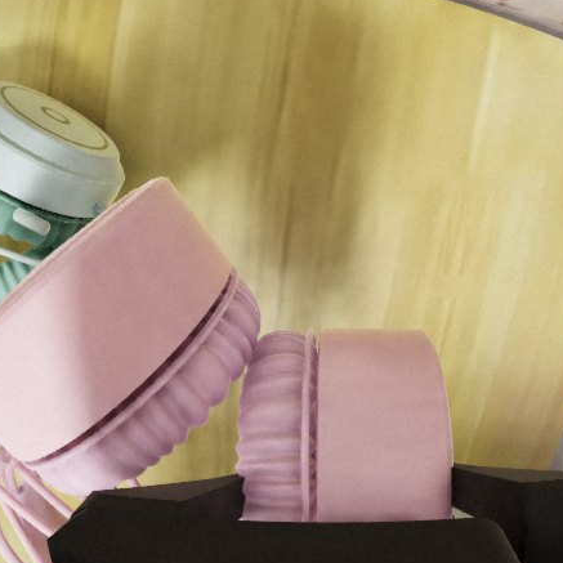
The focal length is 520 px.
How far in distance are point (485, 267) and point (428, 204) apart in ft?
0.191

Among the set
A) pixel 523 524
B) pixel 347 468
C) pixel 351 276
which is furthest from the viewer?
pixel 351 276

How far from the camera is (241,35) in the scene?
0.275 metres

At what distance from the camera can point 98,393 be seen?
0.360 ft

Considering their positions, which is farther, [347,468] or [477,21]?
[477,21]

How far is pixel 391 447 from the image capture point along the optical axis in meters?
0.116

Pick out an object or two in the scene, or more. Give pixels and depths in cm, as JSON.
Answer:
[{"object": "green headphones", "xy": [22, 186], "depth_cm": 20.4}, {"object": "pink headphones", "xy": [160, 300], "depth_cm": 11.7}]

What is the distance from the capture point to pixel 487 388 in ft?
1.143

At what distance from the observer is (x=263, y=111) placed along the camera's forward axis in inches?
11.36

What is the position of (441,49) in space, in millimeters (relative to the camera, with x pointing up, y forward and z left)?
(138, 278, -91)

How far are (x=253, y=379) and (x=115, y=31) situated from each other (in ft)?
0.774

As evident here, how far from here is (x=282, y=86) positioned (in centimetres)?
28.4

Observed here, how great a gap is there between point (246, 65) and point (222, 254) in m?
0.177

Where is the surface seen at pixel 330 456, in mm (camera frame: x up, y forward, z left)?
(-41, 116, -11)

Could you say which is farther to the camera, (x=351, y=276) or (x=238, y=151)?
(x=351, y=276)

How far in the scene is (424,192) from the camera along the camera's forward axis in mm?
305

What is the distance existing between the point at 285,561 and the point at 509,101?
0.302m

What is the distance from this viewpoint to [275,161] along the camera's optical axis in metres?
0.298
